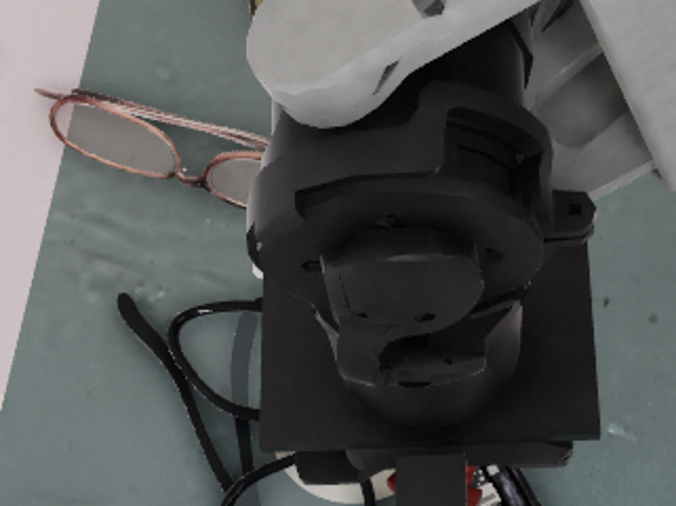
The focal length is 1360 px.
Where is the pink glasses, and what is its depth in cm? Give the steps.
Pixel: (140, 142)
Endpoints: (133, 172), (154, 107)
Apparent size = √((154 - 133)² + (172 - 107)²) = 68 px
True size ≈ 3.0 cm
Distance = focal length · true size / apparent size = 1360 · 3.0 / 68 = 60.0 cm
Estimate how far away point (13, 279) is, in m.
0.598
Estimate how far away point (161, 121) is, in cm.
62.7
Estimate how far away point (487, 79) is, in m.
0.286
